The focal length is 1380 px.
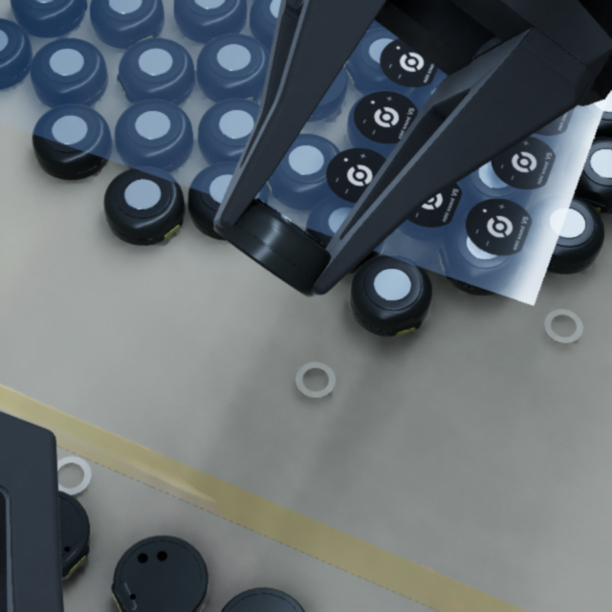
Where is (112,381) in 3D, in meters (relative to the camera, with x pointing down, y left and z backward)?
(0.026, 0.067, -0.480)

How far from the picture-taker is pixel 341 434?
0.472 meters

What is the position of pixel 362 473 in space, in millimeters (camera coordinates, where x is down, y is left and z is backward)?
(57, -19, -465)

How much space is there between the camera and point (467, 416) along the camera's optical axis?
1.563 ft

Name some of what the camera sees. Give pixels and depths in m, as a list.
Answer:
- light grey ring (331, 385): 0.479 m
- black disc (379, 116): 0.518 m

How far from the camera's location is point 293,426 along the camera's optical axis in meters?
0.473

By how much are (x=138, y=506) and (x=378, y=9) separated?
0.213m

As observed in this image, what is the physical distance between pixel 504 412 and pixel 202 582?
12.2 cm

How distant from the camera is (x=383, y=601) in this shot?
443 mm

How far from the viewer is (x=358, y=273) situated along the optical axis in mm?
490

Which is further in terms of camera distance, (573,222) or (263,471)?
(573,222)

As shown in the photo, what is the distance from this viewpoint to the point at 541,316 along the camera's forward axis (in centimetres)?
49.7

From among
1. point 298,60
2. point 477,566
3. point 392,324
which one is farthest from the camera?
point 392,324

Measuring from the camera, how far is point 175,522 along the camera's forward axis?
455 millimetres

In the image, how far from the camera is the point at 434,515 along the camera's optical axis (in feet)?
1.503

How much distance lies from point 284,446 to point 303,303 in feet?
0.185

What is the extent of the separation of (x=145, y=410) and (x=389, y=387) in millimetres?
85

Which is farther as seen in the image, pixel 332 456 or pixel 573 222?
pixel 573 222
